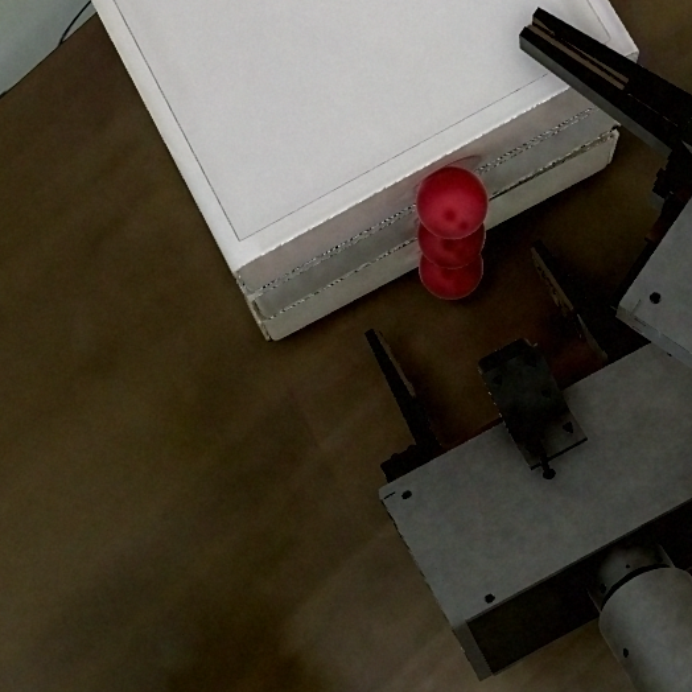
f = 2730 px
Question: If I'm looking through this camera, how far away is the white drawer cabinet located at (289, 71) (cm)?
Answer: 109

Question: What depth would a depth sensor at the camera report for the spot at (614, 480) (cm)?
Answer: 113

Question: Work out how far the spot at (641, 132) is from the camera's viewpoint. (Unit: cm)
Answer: 106

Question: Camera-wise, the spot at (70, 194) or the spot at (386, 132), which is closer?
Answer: spot at (386, 132)

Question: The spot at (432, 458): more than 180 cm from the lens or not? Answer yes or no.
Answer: No.

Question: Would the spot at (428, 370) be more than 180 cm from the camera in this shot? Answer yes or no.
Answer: No.

